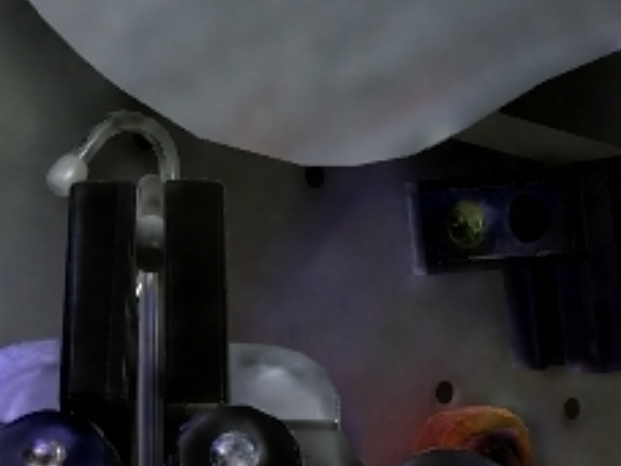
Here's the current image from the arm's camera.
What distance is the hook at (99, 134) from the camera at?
204 mm

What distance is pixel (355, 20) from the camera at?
147 mm

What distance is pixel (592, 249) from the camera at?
253 mm

